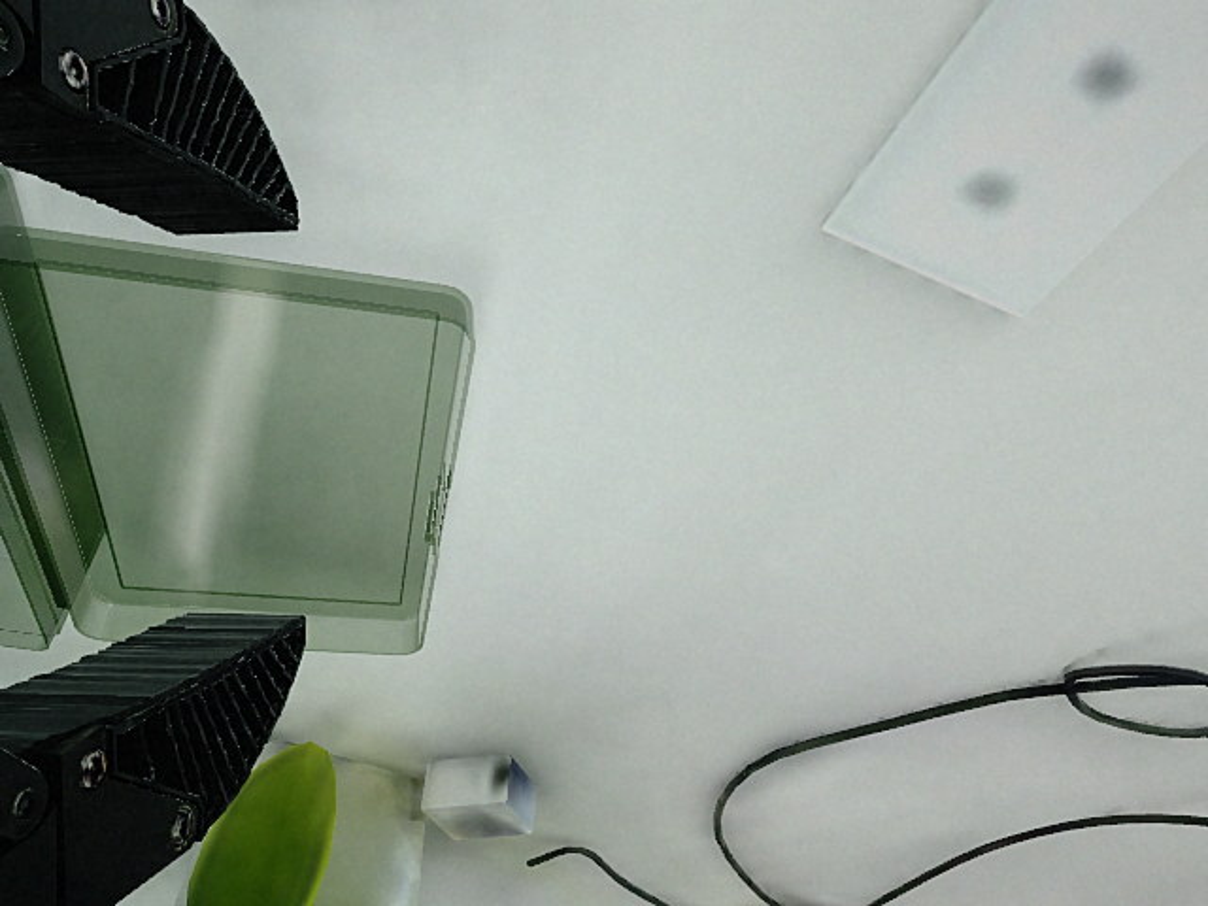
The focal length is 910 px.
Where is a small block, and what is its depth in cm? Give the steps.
Pixel: (459, 797)
Edge pixels: (421, 801), (536, 792)
Size in pixels = √((536 - 421)² + (801 - 792)²) = 115 px
True size ≈ 6.2 cm
Depth = focal length × true size / size in pixels = 910 × 6.2 / 115 = 49.1 cm
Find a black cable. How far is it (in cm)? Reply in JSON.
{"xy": [840, 735], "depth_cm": 44.0}
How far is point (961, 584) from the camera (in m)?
0.350
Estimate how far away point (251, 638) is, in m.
0.164
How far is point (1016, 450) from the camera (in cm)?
29.5
